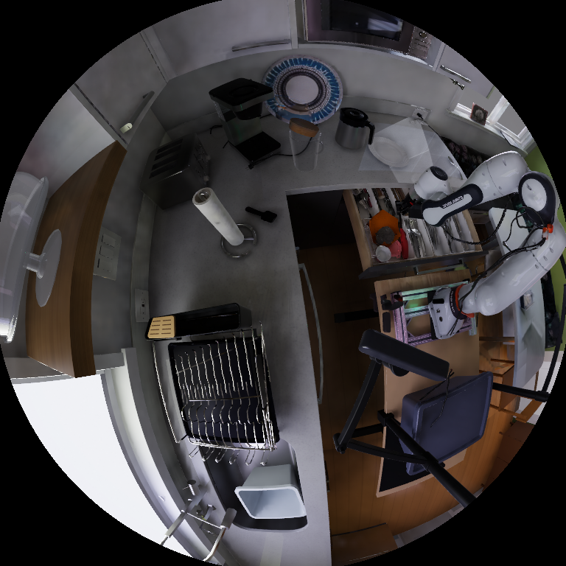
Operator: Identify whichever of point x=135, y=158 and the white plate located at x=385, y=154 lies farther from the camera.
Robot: white plate located at x=385, y=154
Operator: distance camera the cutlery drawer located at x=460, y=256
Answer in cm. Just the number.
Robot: 67.7
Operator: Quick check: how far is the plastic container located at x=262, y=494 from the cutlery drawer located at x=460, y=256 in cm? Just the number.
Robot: 158.4
